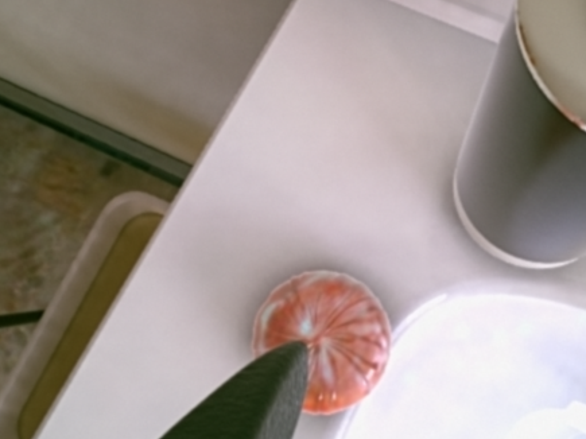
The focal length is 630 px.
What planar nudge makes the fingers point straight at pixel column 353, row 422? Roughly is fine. I'd say 0.03 m left and 0.06 m down.
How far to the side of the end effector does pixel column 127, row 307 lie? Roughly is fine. That's 0.12 m left.
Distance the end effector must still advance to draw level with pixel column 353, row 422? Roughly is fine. Roughly 0.09 m.
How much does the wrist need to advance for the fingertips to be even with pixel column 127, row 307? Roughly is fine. Something like 0.10 m.
